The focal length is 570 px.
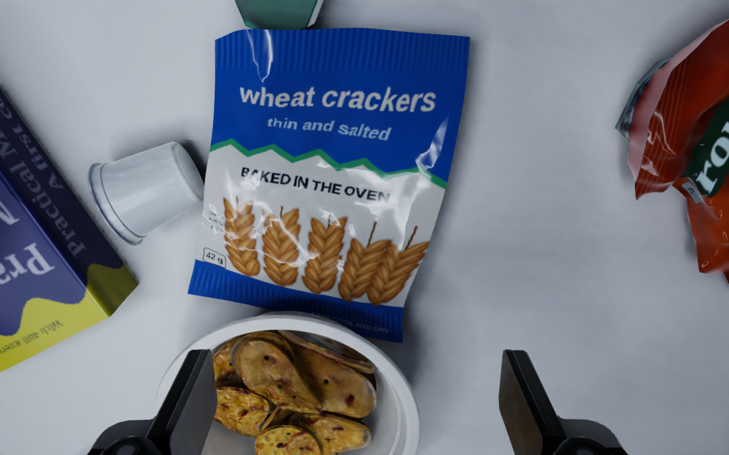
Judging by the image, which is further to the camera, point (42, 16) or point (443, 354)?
point (443, 354)

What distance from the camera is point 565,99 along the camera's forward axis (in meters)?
0.318

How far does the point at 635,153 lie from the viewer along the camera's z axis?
308 millimetres

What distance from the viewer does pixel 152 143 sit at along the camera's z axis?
331mm

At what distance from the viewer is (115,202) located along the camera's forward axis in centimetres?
29.7

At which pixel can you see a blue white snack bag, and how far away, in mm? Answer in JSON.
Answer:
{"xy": [367, 143], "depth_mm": 303}

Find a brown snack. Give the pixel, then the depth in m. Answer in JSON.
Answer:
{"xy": [254, 364], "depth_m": 0.343}

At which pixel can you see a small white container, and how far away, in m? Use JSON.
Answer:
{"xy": [150, 198], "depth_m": 0.299}

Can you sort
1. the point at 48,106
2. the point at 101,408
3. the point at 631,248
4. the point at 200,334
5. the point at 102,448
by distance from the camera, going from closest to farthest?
the point at 102,448, the point at 48,106, the point at 631,248, the point at 200,334, the point at 101,408

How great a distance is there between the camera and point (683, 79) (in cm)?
27.2

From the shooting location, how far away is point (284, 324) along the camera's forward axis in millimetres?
305

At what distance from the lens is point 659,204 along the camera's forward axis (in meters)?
0.341

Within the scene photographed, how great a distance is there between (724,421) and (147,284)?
0.405 meters

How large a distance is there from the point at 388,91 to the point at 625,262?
189 mm

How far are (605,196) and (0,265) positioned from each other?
0.345 m

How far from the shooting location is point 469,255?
35.5 centimetres

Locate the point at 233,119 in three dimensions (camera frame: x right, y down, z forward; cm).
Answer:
(-6.5, -5.4, 28.6)

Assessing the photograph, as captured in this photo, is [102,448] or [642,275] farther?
[642,275]

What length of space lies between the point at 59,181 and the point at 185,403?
0.244 meters

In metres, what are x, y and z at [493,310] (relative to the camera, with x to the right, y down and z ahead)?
(0.083, 0.054, 0.370)
